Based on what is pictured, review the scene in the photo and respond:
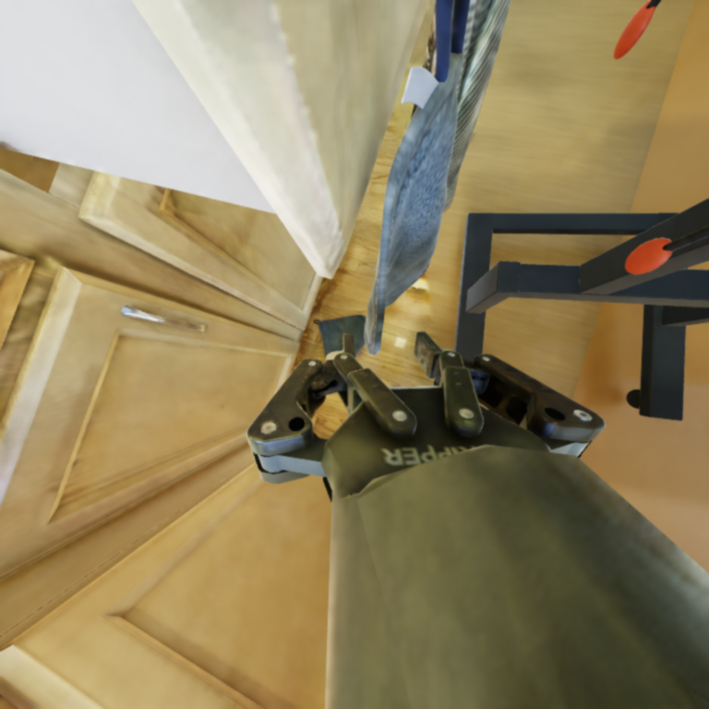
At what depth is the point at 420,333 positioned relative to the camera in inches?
6.34

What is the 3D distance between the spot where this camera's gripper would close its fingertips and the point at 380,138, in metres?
0.130

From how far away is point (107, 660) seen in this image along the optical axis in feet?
0.625

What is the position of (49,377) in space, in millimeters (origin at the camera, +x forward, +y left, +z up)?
(203, 301, -22)

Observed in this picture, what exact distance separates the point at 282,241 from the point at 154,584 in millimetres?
610

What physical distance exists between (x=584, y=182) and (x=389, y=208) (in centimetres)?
124.4

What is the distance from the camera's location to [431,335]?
0.827 meters

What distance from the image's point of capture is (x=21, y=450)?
201 mm

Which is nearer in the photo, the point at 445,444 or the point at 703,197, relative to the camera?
the point at 445,444

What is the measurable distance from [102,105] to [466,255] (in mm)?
841

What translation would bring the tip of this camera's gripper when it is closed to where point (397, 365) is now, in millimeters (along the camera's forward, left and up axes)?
(663, -150, -54)

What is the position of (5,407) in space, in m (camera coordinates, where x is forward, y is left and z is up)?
(0.194, 0.328, -0.050)

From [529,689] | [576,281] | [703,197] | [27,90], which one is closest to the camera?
[529,689]

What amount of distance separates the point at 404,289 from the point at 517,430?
278 millimetres

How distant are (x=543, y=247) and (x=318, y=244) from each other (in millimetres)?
1075

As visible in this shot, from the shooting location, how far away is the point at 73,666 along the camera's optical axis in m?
0.182

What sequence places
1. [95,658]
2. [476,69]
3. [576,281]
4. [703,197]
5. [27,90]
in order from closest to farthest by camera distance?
[27,90], [476,69], [95,658], [576,281], [703,197]

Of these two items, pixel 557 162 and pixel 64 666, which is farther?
pixel 557 162

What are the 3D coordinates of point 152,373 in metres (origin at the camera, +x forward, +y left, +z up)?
(0.305, 0.298, -0.028)

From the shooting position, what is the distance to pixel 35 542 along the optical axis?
231 millimetres

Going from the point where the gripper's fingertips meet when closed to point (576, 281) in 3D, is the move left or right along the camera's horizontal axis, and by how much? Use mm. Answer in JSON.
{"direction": "right", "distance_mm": 505}

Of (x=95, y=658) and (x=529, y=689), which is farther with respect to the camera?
(x=95, y=658)

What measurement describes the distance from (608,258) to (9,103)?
2.572ft

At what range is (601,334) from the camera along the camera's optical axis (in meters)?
0.747

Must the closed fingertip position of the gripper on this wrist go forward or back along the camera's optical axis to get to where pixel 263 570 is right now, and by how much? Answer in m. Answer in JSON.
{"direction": "forward", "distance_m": 0.138}

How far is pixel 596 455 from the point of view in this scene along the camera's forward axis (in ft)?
2.373

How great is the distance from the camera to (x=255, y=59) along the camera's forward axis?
4.6cm
